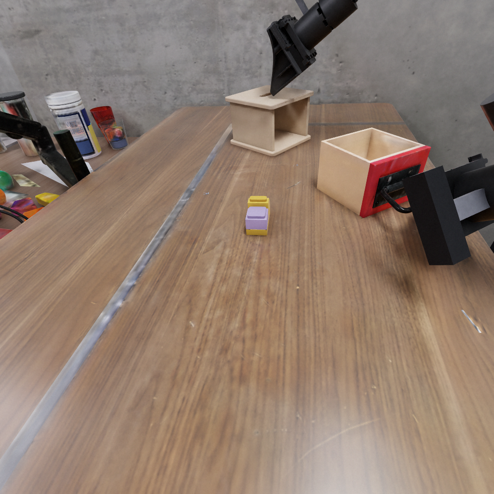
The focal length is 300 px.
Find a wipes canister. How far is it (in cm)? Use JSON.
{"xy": [67, 118], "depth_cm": 98.5}
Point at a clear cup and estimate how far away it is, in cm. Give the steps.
Position in the image: (110, 128)
Endpoints: (110, 119), (117, 149)
Span in pixels = √((117 - 110)² + (149 - 119)²) = 31 px
True span ≈ 11.3 cm
Distance from the camera = focal length · true span / span in pixels = 300 · 11.3 / 31 = 109.4 cm
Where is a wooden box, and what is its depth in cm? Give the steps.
Position in the image: (253, 129)
Endpoints: (231, 118), (308, 123)
Span in pixels = √((308 - 231)² + (123 - 118)²) = 77 px
True span ≈ 19.0 cm
Distance from the camera = focal length · true span / span in pixels = 300 · 19.0 / 77 = 74.0 cm
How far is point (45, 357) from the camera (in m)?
0.311
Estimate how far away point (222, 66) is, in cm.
101.4
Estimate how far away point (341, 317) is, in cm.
32.6
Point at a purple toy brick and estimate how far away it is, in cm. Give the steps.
Position in the image: (261, 213)
Endpoints: (245, 218), (268, 218)
Span in pixels = 268 - 245 = 23 px
True span ≈ 3.3 cm
Distance from the camera = focal length · true span / span in pixels = 300 · 3.3 / 23 = 43.0 cm
